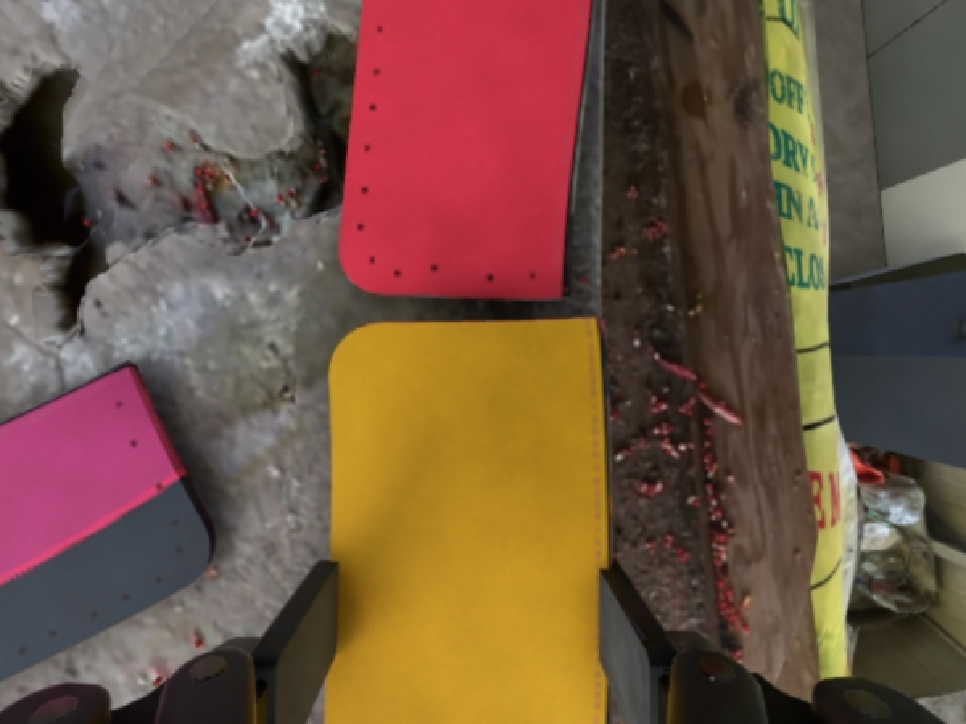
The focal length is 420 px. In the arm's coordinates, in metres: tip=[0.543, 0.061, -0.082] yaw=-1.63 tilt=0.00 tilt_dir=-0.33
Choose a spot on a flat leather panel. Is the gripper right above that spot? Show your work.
Flat leather panel: pixel (79, 485)
Going straight down, the gripper lands at: (467, 553)
Gap right in the picture ~ -0.115 m
Gap up in the picture ~ 0.023 m
Picture right, in the arm's axes = (cos(yaw), sin(yaw)) = (cos(-1.63), sin(-1.63)) = (-0.059, -0.998)
Picture up, in the arm's axes = (-sin(yaw), cos(yaw)) = (0.998, -0.059)
Move = gap right * picture right + gap up * picture up = -0.115 * (-0.059, -0.998) + 0.023 * (0.998, -0.059) = (0.030, 0.113) m
New position = tip + move = (0.543, 0.061) + (0.030, 0.113) = (0.573, 0.174) m
Distance to move = sqrt(0.030**2 + 0.113**2) = 0.117 m
Lined up (within 0.02 m)? 0.117 >= 0.02, so no
